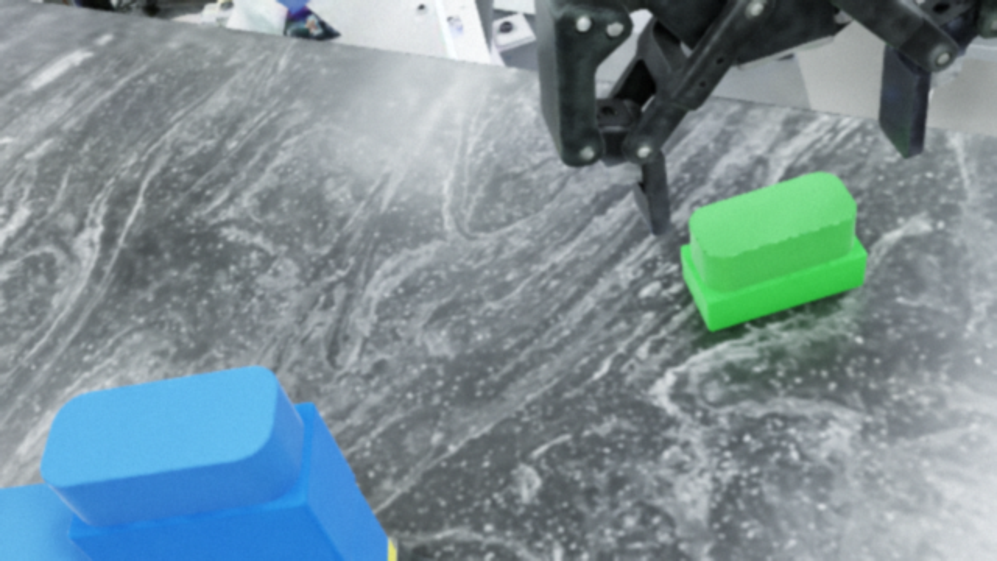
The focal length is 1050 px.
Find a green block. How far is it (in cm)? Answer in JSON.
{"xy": [757, 275], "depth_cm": 39.4}
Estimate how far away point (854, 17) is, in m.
0.314
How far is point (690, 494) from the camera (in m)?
0.367
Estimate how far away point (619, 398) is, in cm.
39.8
